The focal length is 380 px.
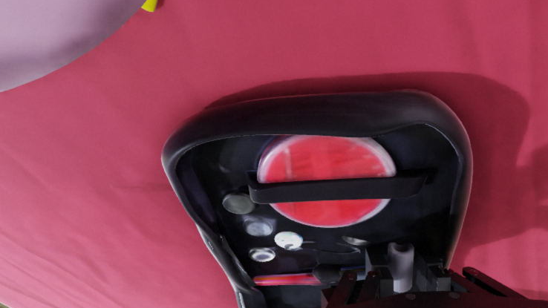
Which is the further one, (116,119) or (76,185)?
(76,185)

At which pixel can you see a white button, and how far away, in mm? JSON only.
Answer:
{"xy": [279, 240], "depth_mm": 191}

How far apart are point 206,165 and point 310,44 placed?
70 millimetres

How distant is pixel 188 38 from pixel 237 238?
0.11 m

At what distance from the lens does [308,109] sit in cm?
12.5

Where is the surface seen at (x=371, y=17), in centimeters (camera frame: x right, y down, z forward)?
(3.0, -4.2, 11.2)

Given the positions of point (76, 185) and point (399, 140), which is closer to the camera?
point (399, 140)

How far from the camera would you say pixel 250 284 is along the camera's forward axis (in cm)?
21.3

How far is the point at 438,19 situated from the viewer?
0.360 ft

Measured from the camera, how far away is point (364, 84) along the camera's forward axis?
129mm

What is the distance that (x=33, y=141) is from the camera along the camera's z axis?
0.17 meters

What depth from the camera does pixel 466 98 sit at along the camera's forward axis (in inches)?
5.00

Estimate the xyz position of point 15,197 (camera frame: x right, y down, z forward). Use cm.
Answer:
(-12.9, 2.1, 20.3)

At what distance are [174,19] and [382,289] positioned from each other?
0.13 metres

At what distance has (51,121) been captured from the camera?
6.38 inches

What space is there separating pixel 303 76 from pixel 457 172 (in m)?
0.07

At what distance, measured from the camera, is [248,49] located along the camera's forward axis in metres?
0.13

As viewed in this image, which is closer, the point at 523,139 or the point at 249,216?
the point at 523,139
